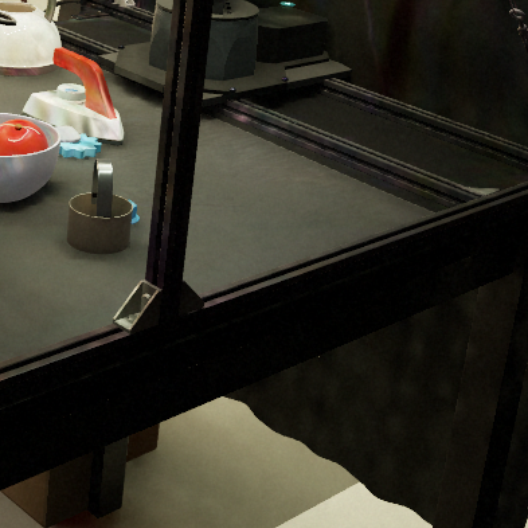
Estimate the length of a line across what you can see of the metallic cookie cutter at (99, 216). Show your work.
Real size ≈ 8.0 cm
Edge pixels: (97, 253), (104, 158)
Apparent size = √((104 − 97)² + (253 − 158)²) = 95 px
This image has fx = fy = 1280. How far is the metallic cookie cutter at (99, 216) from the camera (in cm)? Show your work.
Depth = focal length × real size / apparent size = 1280 × 8.0 / 95 = 107.8 cm
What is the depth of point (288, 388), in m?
1.732
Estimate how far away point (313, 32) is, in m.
1.609
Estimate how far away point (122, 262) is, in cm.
106.7
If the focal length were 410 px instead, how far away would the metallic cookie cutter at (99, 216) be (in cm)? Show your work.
Depth = focal length × real size / apparent size = 410 × 8.0 / 95 = 34.5 cm
